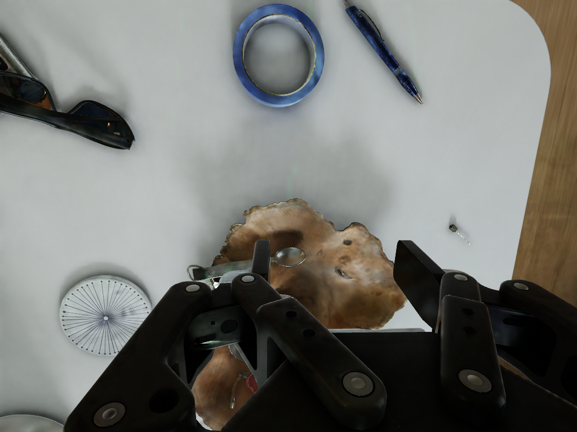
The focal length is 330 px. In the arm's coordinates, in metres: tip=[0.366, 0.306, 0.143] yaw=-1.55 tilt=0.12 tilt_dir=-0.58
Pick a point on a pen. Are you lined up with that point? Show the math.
Pen: pixel (391, 61)
Going straight down, the gripper lands at: (284, 188)
Gap right in the picture ≈ 0.115 m
Gap up in the picture ≈ 0.142 m
Picture right, in the arm's axes = (cos(yaw), sin(yaw)) = (cos(-1.55), sin(-1.55)) = (0.021, -1.000)
Picture up, in the arm's axes = (-sin(yaw), cos(yaw)) = (1.000, 0.021)
Move = gap right × picture right + gap up × picture up = 0.115 × (0.021, -1.000) + 0.142 × (1.000, 0.021) = (0.144, -0.112) m
Target = tip + move = (0.366, 0.306) + (0.144, -0.112) = (0.510, 0.194) m
Distance to move = √(0.144² + (-0.112)²) = 0.182 m
Lined up (within 0.02 m)? 0.182 ≥ 0.02, so no
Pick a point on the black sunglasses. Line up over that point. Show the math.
Black sunglasses: pixel (87, 114)
Going straight down, the gripper lands at: (284, 188)
Gap right in the picture ≈ -0.209 m
Gap up in the picture ≈ 0.079 m
Picture right, in the arm's axes = (cos(yaw), sin(yaw)) = (cos(-1.55), sin(-1.55)) = (0.021, -1.000)
Picture up, in the arm's axes = (-sin(yaw), cos(yaw)) = (1.000, 0.021)
Move = gap right × picture right + gap up × picture up = -0.209 × (0.021, -1.000) + 0.079 × (1.000, 0.021) = (0.075, 0.211) m
Target = tip + move = (0.366, 0.306) + (0.075, 0.211) = (0.441, 0.517) m
Distance to move = √(0.075² + 0.211²) = 0.224 m
Already lined up (within 0.02 m)? 0.224 ≥ 0.02, so no
